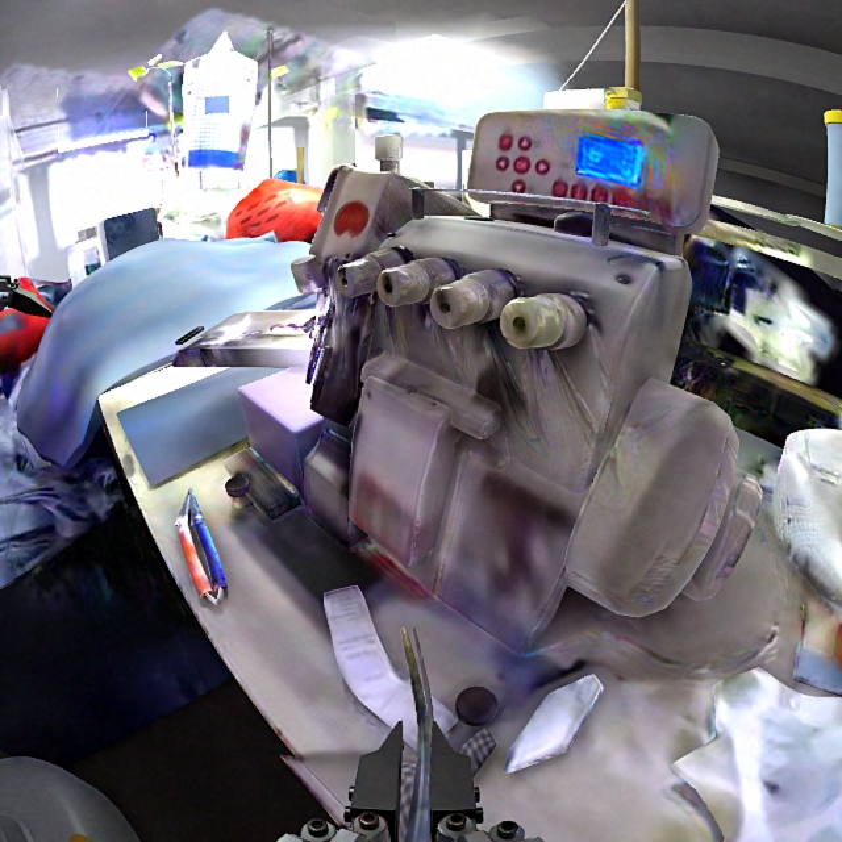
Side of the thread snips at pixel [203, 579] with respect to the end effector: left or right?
Left.

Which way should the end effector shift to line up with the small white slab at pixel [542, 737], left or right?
Right.

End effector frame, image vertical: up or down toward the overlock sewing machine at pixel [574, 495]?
Up.

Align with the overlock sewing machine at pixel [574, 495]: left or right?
Right.

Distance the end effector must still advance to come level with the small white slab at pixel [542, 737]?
4 centimeters.

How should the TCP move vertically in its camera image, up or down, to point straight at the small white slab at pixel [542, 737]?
Down.

